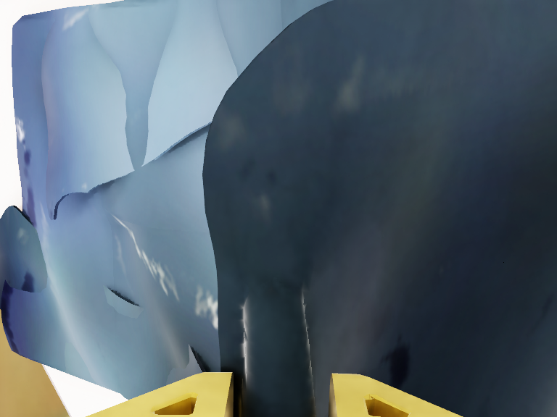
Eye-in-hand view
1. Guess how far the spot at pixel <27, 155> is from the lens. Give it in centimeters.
35.0 centimeters, roughly.
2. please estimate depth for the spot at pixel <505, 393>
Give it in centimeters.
The camera is 14.9 centimeters from the spot at pixel <505, 393>.
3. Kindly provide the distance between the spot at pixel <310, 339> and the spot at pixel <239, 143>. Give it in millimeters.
approx 31 millimeters
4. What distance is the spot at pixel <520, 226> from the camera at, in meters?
The depth is 0.150 meters.
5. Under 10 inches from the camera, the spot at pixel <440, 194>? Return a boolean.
True
